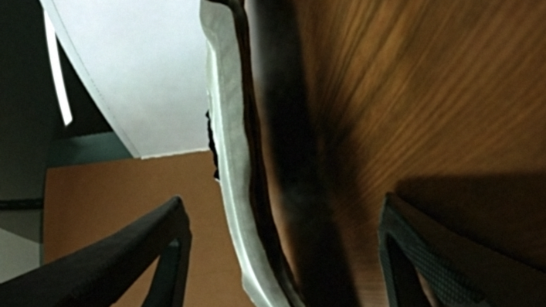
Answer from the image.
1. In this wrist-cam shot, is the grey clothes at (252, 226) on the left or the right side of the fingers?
left
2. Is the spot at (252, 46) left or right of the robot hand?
left
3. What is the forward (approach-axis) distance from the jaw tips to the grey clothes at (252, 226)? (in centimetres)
1.9 centimetres
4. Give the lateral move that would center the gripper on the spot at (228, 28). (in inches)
left by 1.1 inches
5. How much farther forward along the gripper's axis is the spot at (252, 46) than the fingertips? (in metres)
0.346 metres
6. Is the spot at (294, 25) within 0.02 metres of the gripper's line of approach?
no
